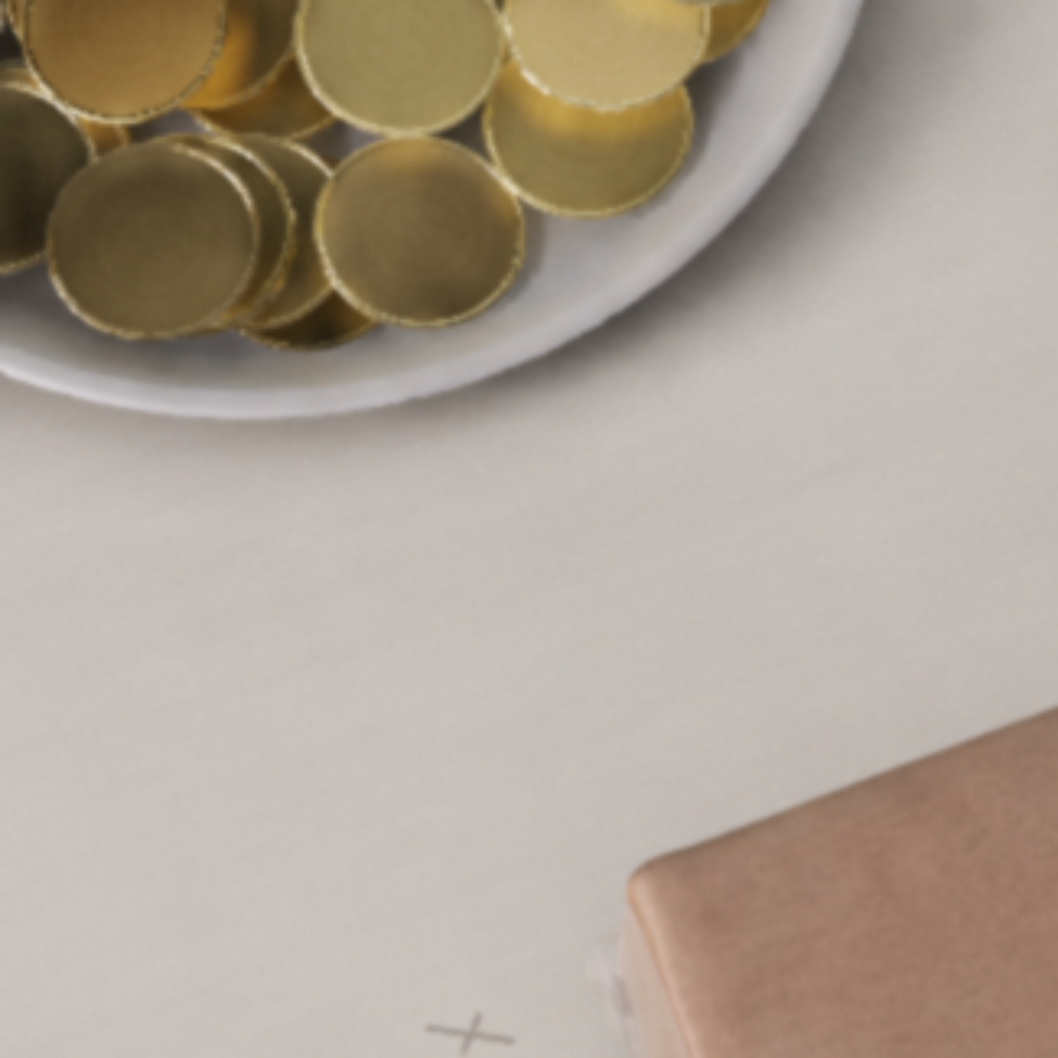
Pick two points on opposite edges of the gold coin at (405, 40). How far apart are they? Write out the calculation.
True span: about 3.3 cm
Opposite edges: (297, 40), (504, 40)
Span in the image = 504 - 297 = 207 px
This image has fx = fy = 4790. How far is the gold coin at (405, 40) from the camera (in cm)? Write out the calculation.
Distance from the camera = focal length * true span / span in the image = 4790 * 3.3 / 207 = 76.4 cm
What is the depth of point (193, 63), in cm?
76.8
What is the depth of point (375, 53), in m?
0.771
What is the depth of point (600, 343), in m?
0.765
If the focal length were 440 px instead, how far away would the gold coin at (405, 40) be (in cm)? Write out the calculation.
Distance from the camera = focal length * true span / span in the image = 440 * 3.3 / 207 = 7.0 cm
